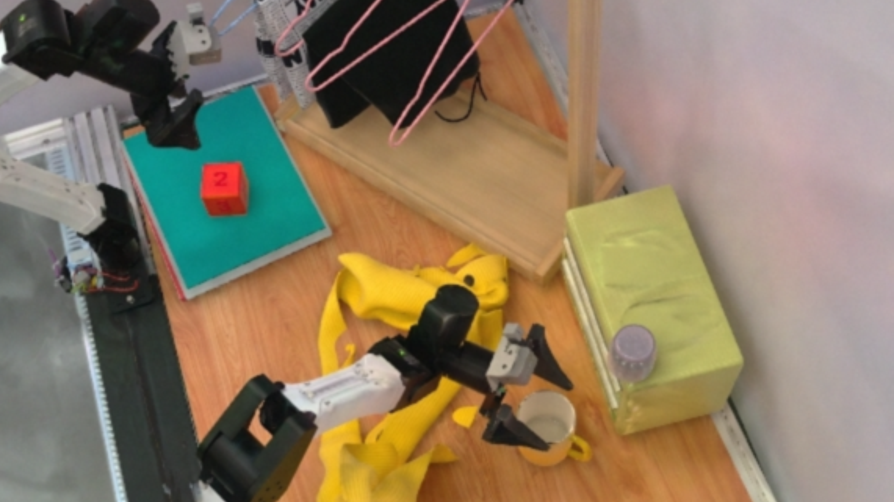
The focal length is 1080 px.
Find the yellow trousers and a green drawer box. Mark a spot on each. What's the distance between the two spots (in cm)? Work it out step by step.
Yellow trousers: pixel (368, 474), depth: about 125.7 cm
Green drawer box: pixel (609, 280), depth: about 143.3 cm
Difference across the image: about 39.1 cm
Depth difference = 143.3 - 125.7 = 17.6 cm
Straight-line distance = sqrt(difference across the image^2 + depth difference^2) = sqrt(39.1^2 + 17.6^2) = 42.9 cm
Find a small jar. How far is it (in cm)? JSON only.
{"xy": [617, 368], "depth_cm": 134.3}
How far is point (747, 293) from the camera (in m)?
1.42
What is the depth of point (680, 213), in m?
1.47
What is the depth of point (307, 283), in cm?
167.9
